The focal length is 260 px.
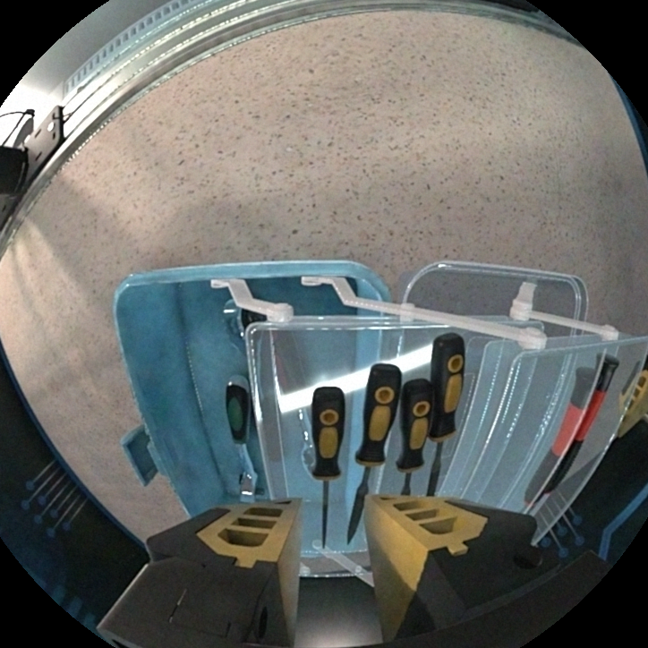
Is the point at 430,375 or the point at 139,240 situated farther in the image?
the point at 139,240

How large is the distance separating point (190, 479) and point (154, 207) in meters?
0.234

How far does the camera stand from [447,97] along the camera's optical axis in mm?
142

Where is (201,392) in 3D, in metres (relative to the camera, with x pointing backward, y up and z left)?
(-0.213, -0.061, 0.108)

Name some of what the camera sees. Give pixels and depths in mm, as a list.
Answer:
- ratchet wrench [239,389]: 187 mm

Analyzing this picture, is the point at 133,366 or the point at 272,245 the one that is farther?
the point at 272,245

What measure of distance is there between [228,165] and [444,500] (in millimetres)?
225

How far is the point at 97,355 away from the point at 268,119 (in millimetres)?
278

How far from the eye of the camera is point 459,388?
4.36 inches

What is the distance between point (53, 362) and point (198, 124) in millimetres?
334

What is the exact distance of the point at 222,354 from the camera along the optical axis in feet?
0.663

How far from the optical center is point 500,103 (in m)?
0.138

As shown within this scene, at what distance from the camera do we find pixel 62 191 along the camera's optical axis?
0.506 ft

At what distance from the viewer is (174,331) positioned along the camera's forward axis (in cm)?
18.2

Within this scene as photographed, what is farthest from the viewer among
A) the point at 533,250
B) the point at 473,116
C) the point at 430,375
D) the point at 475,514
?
the point at 533,250

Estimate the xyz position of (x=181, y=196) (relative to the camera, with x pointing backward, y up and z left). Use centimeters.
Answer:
(-16.7, 9.9, 11.0)

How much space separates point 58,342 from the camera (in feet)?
0.664

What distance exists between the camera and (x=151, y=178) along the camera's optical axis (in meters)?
0.161
